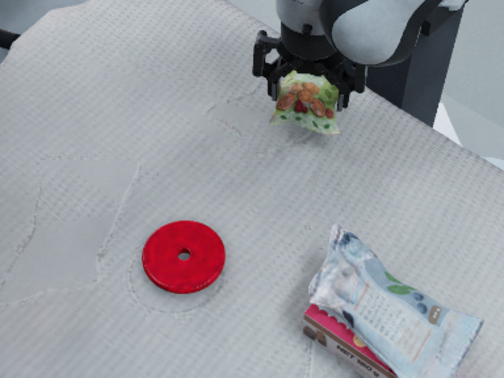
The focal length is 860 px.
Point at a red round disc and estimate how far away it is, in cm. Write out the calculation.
Pixel: (202, 247)
Endpoints: (141, 257), (225, 257)
Apparent span = 225 - 141 = 84 px
Real span: about 9.7 cm
Depth = focal length * real span / apparent span = 860 * 9.7 / 84 = 99.3 cm
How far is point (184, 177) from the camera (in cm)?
108.2
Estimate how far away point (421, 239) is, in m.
1.054
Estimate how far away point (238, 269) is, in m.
1.011
